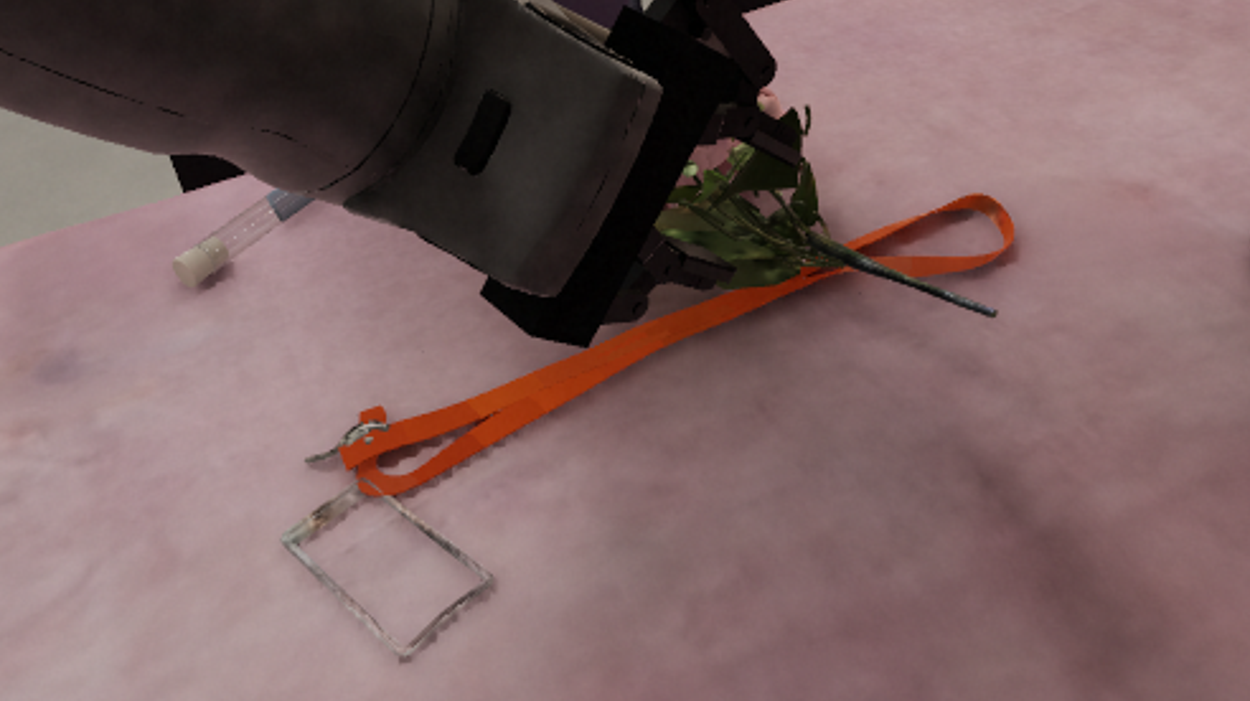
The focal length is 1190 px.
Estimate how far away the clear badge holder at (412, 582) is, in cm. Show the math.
Actual size ~ 5.3 cm
Edges: (343, 604), (423, 521)
Apparent size = sqrt((423 - 343)**2 + (604 - 521)**2) = 115 px
Distance from the camera = focal length * actual size / apparent size = 1190 * 5.3 / 115 = 54.8 cm
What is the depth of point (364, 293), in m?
0.686
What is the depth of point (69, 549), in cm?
56.2
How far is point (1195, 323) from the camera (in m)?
0.564
